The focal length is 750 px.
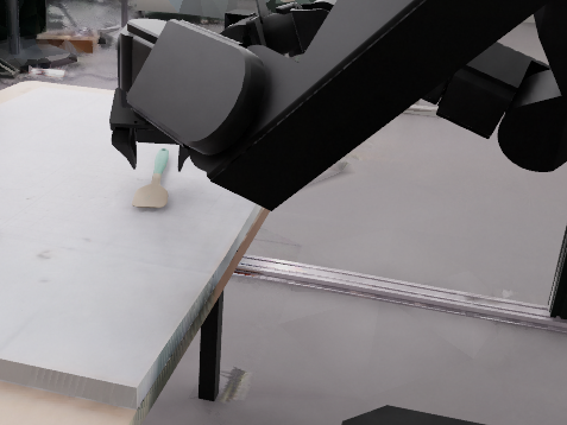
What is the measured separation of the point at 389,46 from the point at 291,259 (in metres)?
1.755

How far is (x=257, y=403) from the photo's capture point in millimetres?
1562

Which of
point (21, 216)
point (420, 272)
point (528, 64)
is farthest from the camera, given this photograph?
point (420, 272)

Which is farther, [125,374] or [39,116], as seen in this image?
[39,116]

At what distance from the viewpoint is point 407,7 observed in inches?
17.42

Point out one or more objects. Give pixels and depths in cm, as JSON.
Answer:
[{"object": "green handled beige spatula", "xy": [149, 197], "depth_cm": 89.4}]

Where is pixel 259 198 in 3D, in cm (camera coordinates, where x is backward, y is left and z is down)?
(-55.5, 1.8, -1.0)

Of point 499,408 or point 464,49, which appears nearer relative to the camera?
point 464,49

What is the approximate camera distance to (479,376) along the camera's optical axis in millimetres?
1718

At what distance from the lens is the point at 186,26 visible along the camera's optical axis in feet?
1.950

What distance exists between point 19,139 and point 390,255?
1401mm

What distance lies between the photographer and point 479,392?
5.457 feet

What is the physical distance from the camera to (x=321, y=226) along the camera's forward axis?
7.995 feet

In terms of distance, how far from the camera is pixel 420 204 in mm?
2668

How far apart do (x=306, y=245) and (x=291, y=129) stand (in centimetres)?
180.0

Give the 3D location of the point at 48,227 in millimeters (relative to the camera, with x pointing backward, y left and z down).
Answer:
(-809, 258, 16)

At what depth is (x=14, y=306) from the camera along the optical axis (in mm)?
651

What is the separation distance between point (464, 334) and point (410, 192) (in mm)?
963
